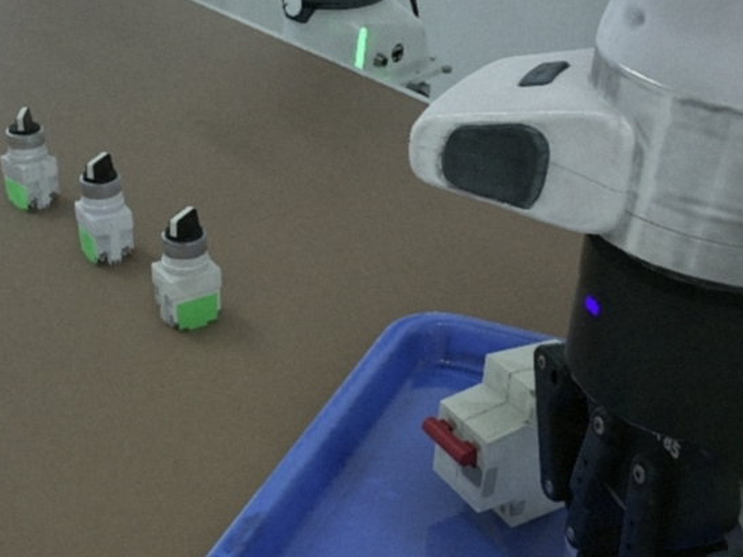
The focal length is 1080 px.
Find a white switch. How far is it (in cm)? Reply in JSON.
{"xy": [179, 292], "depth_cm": 65.2}
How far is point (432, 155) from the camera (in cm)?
30.8
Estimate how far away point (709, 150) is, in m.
0.256
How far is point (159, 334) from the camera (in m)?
0.666
